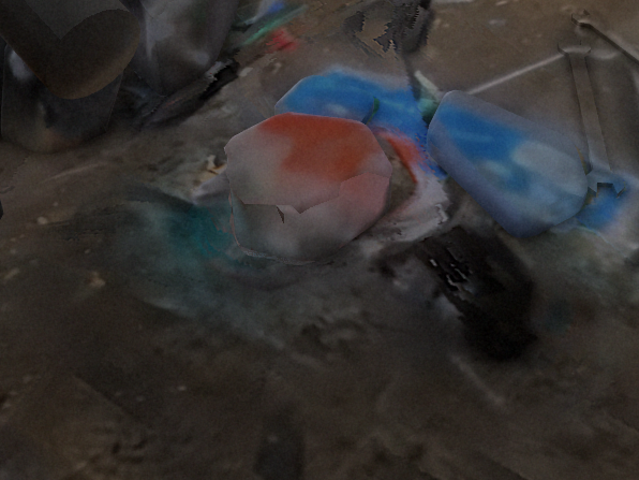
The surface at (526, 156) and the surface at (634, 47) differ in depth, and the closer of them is the surface at (526, 156).
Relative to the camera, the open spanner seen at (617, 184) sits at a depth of 26 in.
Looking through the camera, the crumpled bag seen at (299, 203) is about 23 in away.
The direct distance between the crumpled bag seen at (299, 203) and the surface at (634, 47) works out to 15 in.
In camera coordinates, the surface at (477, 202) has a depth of 26 in.
